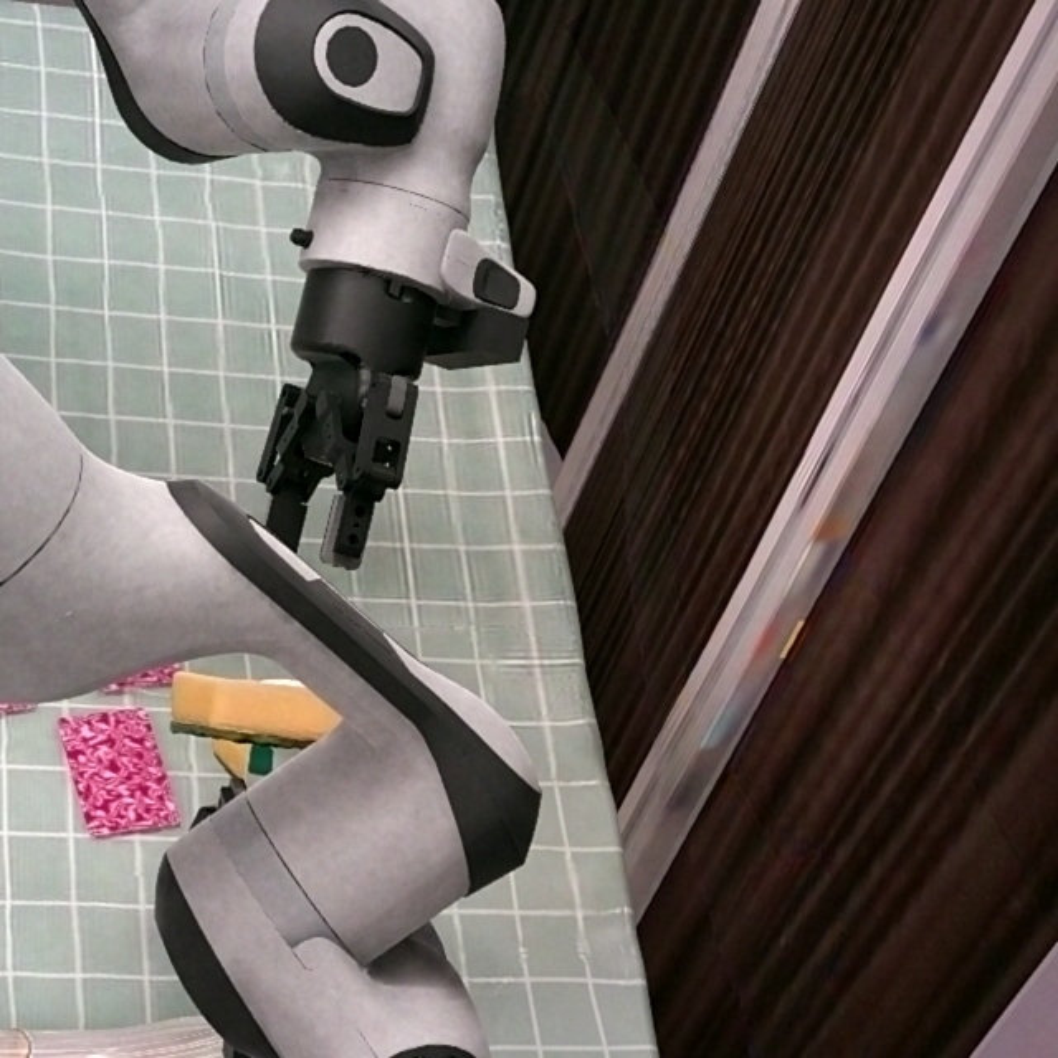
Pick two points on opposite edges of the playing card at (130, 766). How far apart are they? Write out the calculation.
Actual size: about 5.8 cm
Endpoints: (74, 784), (161, 757)
Apparent size = sqrt((161 - 74)^2 + (784 - 757)^2) = 91 px
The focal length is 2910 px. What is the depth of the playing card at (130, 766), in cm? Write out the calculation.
Depth = focal length * actual size / apparent size = 2910 * 5.8 / 91 = 185.5 cm
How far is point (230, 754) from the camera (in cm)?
171.8
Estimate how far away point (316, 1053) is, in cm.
127.4
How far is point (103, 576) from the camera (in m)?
1.14
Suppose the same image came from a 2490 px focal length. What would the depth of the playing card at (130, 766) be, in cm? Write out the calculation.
Depth = focal length * actual size / apparent size = 2490 * 5.8 / 91 = 158.7 cm
